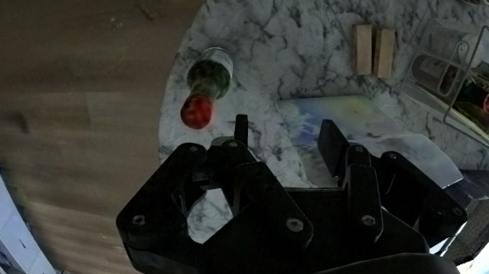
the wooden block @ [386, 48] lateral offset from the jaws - 19 centimetres right
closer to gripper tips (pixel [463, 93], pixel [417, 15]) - pixel [463, 93]
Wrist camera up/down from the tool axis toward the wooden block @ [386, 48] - up
